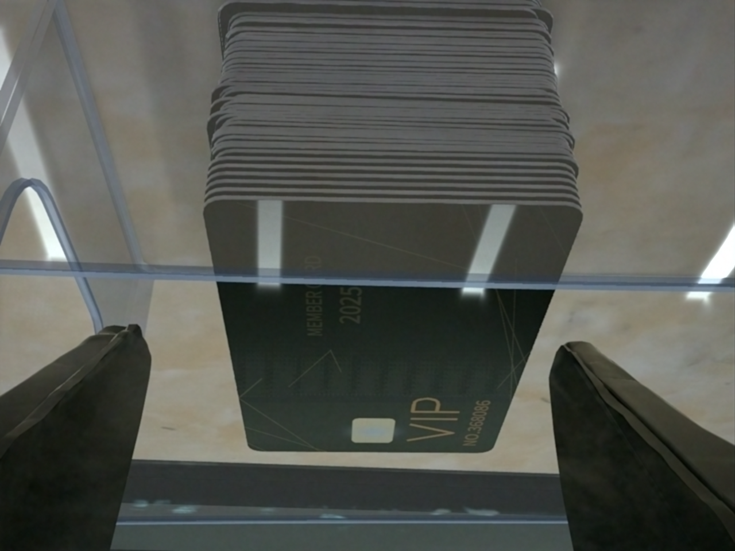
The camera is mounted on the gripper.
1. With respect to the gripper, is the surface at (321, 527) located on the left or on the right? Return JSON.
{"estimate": "left"}
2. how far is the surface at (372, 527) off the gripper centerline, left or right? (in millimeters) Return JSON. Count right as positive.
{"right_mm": 6}
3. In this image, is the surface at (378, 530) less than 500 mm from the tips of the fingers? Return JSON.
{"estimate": true}
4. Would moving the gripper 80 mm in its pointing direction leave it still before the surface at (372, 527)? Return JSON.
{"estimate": false}
